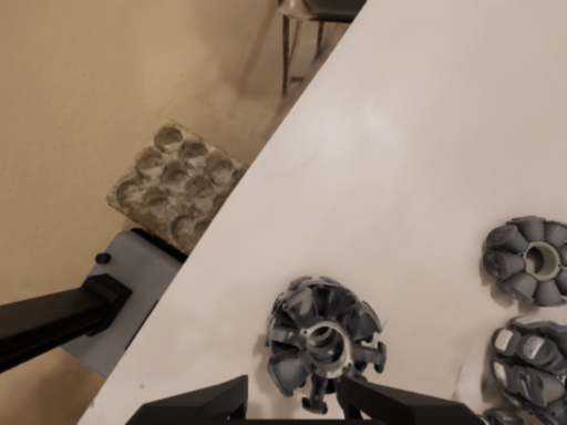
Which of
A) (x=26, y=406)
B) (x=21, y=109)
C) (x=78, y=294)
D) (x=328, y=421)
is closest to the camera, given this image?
(x=328, y=421)

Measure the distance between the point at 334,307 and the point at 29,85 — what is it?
5.848 feet

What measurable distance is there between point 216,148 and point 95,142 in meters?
0.714

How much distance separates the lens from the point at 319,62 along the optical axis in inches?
47.57

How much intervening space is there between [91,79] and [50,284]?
3.280 feet

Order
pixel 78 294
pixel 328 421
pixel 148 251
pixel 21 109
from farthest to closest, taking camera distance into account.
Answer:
1. pixel 21 109
2. pixel 148 251
3. pixel 78 294
4. pixel 328 421

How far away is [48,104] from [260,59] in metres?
1.069

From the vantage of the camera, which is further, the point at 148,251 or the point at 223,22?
the point at 223,22

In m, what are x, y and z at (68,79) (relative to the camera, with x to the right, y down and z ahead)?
(-1.072, -0.664, 1.187)

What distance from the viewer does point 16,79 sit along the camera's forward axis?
3.889 ft

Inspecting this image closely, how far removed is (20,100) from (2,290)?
0.907 m

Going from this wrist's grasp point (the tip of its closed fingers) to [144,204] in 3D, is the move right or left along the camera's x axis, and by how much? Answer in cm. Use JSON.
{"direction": "left", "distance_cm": 50.5}

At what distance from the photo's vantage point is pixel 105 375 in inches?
33.05

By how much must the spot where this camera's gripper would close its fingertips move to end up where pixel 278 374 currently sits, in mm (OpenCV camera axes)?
(-9, 17, 36)

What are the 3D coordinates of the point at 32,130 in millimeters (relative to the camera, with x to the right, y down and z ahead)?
(-1213, -399, 1153)

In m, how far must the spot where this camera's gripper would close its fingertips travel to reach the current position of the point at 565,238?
0.294

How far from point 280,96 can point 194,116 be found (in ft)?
1.430

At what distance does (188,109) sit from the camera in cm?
117.2

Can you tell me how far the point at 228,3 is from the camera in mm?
1246

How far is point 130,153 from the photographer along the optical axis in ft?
3.748

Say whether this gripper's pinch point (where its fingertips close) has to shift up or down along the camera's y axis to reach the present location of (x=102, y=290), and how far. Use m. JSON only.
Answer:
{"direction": "down", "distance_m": 0.163}

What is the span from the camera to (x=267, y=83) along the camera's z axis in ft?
3.911

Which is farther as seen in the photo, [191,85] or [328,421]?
[191,85]

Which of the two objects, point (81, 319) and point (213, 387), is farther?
point (81, 319)

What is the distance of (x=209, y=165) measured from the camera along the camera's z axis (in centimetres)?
87.6

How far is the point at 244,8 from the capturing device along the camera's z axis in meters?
1.243

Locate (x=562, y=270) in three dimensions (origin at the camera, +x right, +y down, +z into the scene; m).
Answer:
(0.268, 0.056, 0.229)
